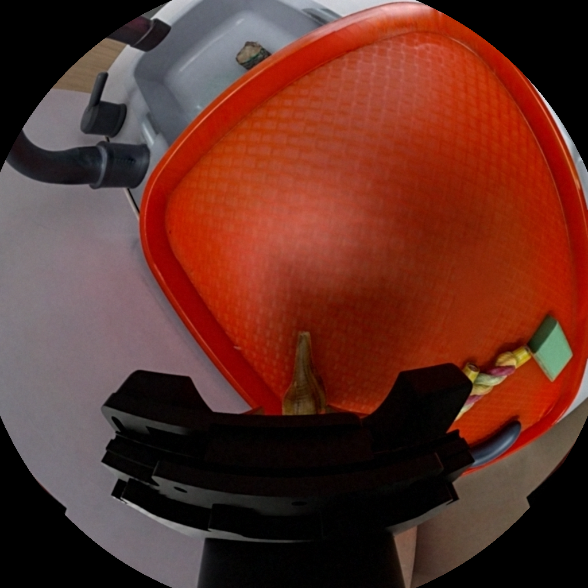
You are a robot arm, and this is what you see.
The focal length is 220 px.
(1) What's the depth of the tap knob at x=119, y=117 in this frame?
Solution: around 117 mm
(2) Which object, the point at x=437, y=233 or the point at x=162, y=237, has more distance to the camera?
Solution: the point at x=162, y=237
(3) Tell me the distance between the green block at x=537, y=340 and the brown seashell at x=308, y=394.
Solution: around 174 mm
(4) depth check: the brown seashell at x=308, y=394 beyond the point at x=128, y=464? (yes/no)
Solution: yes
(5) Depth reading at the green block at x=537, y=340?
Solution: around 83 mm
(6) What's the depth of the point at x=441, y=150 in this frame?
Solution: around 79 mm
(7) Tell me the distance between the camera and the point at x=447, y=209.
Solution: around 90 mm
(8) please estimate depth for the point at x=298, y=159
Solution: around 104 mm
